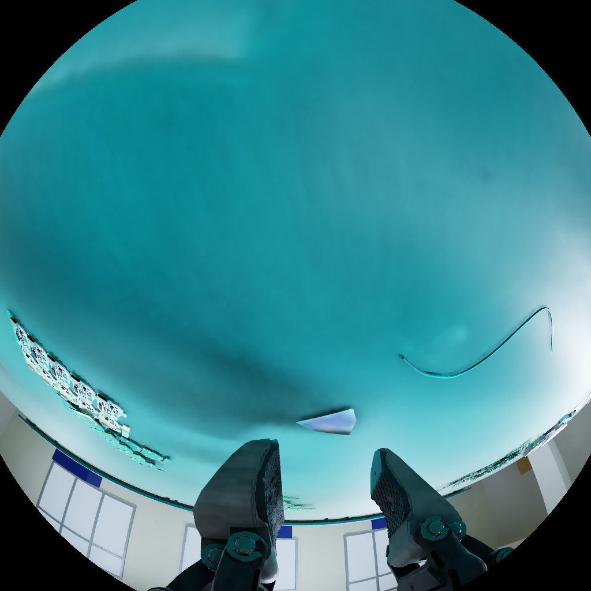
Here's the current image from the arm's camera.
Distance from camera to the green circuit board panel at (x=112, y=441) minus distance to the white angular scrap at (x=344, y=420): what is it? Answer in centimeters. Round it. Spell it out.
=> four centimetres
How much extra depth does the spot at (x=233, y=428) have over the thin wire at (x=416, y=369)? Answer in centimeters. Round it. Spell it out.
=> three centimetres
Give the depth of the spot at (x=484, y=380) relative to the camera. Answer in centimeters. Round it. Spell it out.
=> eight centimetres
